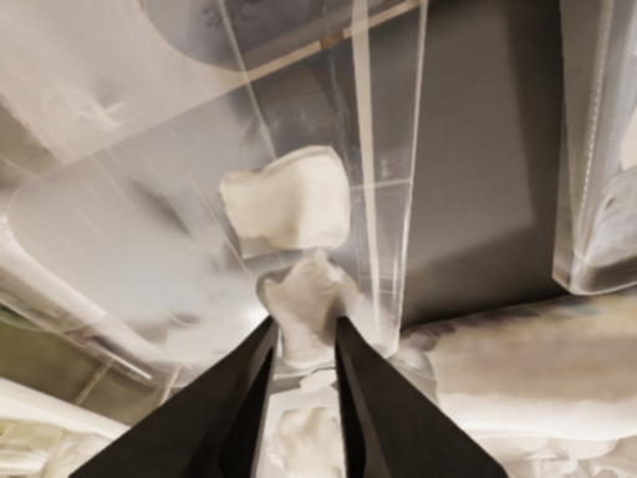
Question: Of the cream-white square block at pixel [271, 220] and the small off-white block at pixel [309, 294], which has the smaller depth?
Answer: The small off-white block

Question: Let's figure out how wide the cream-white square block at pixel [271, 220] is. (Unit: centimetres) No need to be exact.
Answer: Around 7 centimetres

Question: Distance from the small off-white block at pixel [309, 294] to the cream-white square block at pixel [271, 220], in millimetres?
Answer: Around 52 millimetres

